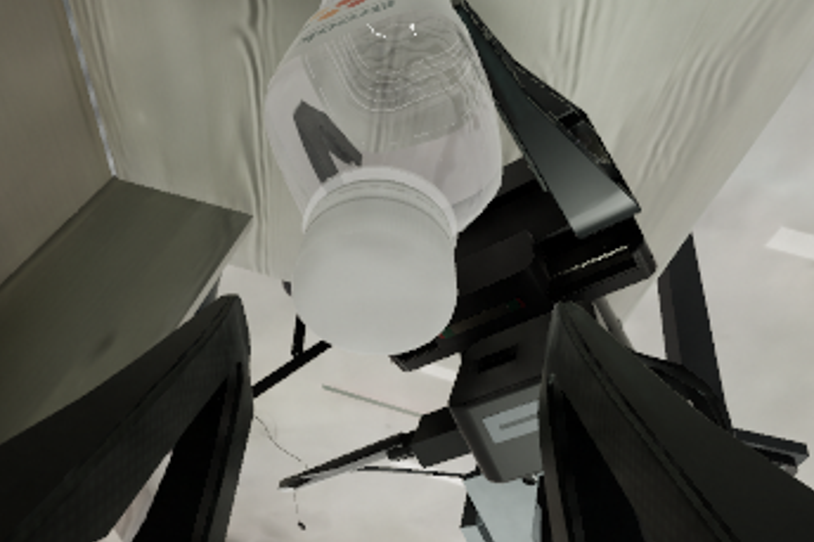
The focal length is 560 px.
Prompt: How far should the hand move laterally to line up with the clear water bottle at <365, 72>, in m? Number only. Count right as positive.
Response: -0.008

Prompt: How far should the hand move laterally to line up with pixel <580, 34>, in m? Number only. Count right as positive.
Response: 0.098

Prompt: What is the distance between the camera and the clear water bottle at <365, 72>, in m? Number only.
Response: 0.131

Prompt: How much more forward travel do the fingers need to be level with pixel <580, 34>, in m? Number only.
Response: 0.252

